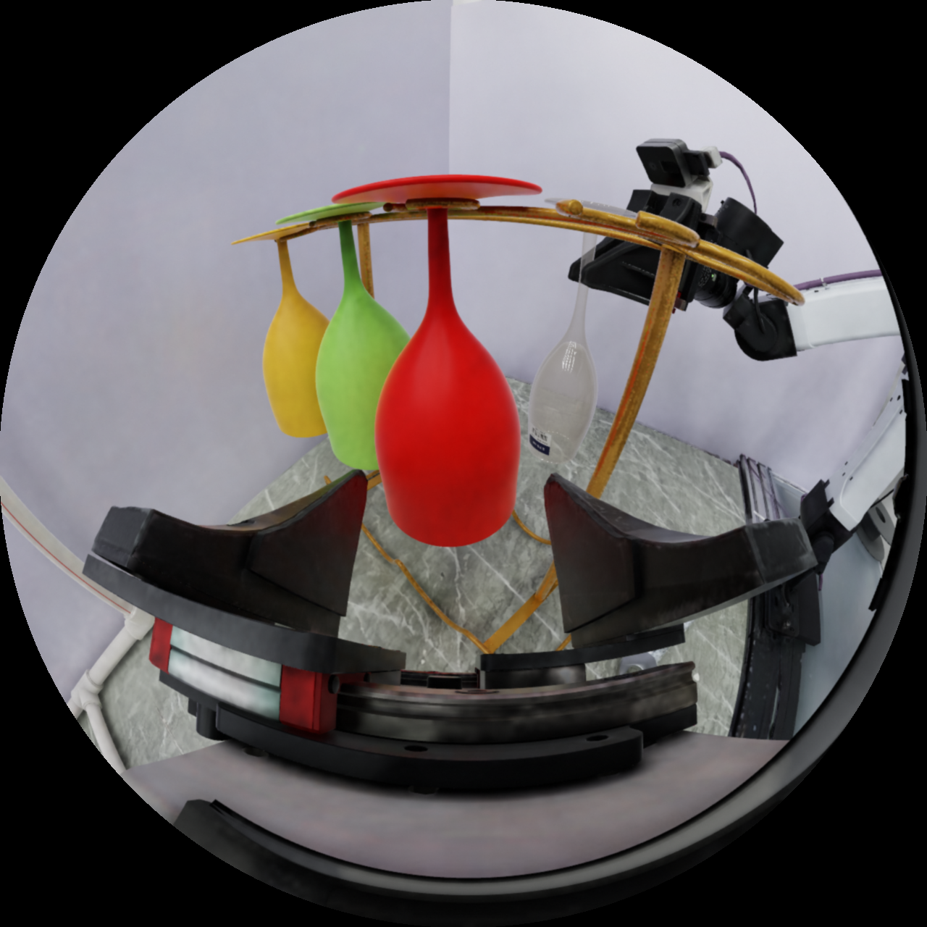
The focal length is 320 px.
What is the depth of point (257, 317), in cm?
31.8
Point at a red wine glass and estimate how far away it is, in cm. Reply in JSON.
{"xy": [446, 407], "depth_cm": 12.5}
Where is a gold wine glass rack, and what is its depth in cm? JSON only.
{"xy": [687, 240], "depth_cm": 4.1}
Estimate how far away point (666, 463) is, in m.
0.476
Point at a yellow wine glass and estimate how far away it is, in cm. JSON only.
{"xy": [303, 418], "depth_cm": 23.5}
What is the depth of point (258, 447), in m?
0.398
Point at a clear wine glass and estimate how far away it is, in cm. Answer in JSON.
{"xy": [558, 439], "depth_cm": 25.9}
